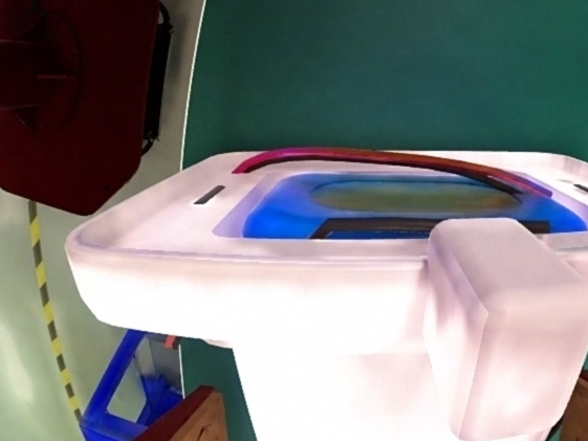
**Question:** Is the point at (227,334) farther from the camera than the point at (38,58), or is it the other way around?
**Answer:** It would be the point at (38,58).

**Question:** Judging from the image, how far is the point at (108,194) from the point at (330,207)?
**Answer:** My estimate is 29.4 inches.

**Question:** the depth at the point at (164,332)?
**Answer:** Roughly 1.5 inches.

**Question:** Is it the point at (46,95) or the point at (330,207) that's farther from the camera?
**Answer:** The point at (46,95), it's more distant.

